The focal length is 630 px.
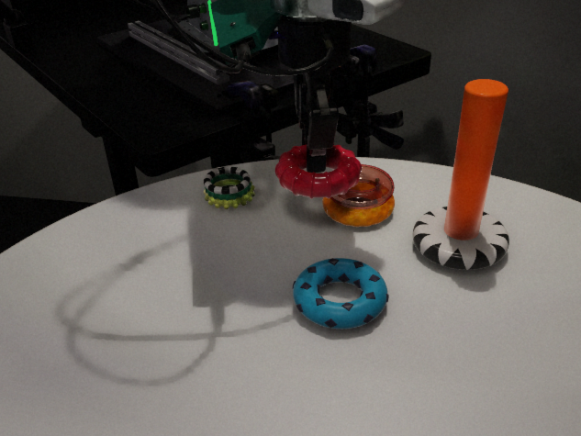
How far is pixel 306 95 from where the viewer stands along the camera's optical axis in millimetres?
689

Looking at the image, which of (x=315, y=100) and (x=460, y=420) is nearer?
(x=460, y=420)

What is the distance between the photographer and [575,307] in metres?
0.641

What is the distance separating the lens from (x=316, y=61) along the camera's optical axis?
64.2cm

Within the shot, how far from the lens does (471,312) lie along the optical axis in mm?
639

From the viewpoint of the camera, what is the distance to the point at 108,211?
808mm

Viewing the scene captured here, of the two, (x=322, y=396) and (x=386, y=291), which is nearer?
(x=322, y=396)

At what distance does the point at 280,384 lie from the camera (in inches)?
22.31

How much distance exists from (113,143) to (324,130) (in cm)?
47.7

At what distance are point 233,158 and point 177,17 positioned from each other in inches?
12.33

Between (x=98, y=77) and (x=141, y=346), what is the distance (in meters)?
0.710

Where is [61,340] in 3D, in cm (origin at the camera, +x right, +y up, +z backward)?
(-22.8, -12.3, -61.8)

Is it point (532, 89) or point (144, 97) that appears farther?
point (532, 89)

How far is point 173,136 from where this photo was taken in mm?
968

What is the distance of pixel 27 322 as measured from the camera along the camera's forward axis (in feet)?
2.103

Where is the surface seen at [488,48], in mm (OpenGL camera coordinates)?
(655, 559, -2160)

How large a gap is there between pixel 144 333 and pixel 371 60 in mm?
658
